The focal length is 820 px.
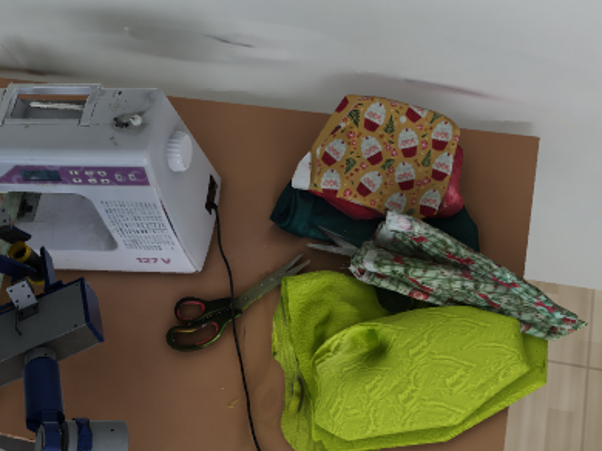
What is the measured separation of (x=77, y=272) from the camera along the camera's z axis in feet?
4.46

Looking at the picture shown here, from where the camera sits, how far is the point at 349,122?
4.208ft

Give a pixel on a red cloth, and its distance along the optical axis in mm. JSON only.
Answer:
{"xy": [448, 203], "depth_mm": 1223}

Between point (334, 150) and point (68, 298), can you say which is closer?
point (68, 298)

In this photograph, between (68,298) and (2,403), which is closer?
(68,298)

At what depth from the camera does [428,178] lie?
4.071 feet

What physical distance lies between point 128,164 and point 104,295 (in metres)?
0.32

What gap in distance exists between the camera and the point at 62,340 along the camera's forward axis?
1058 millimetres

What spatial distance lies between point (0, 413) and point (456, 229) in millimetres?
740

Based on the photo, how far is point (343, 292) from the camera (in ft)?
4.03

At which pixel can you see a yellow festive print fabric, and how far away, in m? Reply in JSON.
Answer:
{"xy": [383, 170], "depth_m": 1.264}

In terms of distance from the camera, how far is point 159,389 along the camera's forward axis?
4.106 ft

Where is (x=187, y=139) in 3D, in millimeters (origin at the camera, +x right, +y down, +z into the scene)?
(-161, -122, 1171)

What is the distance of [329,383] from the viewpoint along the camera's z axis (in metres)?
1.16

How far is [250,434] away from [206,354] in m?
0.14

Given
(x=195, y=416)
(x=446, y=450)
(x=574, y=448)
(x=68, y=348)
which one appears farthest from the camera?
(x=574, y=448)

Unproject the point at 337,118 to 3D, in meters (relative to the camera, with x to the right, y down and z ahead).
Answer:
(0.057, -0.169, 1.287)

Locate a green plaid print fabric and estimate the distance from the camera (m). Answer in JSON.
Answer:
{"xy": [395, 247], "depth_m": 1.224}

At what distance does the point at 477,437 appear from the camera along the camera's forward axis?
45.00 inches

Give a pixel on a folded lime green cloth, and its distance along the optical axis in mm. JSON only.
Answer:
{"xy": [298, 311], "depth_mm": 1245}

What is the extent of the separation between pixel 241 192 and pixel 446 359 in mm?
450
